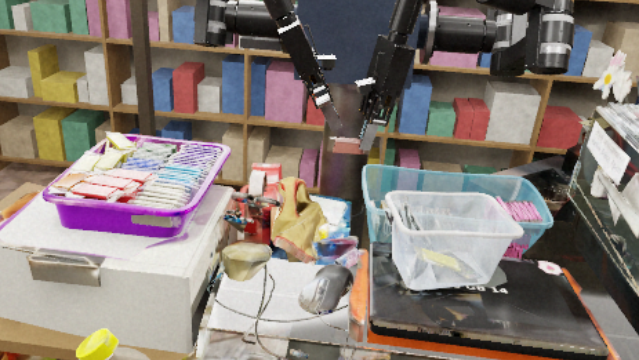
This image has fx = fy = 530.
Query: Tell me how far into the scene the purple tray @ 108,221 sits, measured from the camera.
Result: 34.0 in
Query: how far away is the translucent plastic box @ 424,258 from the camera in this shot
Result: 33.4 in
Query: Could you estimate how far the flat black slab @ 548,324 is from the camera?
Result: 32.8 in
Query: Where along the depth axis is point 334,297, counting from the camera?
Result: 35.2 in
